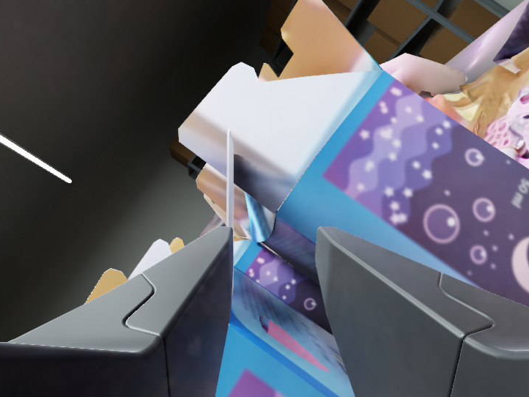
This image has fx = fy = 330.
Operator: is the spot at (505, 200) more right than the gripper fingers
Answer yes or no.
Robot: Yes.
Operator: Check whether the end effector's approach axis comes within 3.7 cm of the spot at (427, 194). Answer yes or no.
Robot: No.
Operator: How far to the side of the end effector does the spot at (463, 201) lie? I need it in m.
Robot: 0.094 m to the right.
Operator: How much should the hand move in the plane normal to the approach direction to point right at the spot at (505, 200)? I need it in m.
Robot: 0.117 m to the right, 0.012 m down.
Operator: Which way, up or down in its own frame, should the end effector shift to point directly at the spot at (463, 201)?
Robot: Down.
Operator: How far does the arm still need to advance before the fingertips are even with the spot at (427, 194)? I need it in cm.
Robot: 6.6 cm.
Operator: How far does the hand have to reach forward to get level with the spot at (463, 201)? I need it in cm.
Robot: 6.8 cm.
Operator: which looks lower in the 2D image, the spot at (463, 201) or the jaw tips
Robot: The jaw tips.
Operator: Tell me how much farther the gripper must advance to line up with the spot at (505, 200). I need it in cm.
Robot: 7.2 cm.
